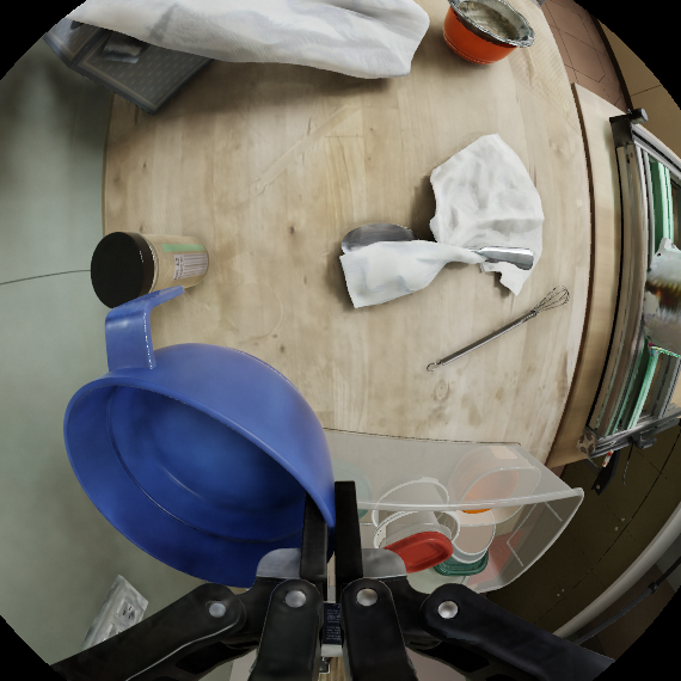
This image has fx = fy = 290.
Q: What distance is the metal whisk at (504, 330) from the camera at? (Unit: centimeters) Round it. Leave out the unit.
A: 25
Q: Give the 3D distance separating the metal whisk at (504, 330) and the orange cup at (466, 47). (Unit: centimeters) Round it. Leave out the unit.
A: 28
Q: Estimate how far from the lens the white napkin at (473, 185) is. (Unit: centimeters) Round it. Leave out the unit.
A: 22
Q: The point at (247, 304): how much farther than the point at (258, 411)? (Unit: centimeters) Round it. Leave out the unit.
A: 18
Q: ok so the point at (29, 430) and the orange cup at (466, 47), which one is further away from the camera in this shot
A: orange cup at (466, 47)
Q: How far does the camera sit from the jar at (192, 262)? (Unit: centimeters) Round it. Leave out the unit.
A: 20
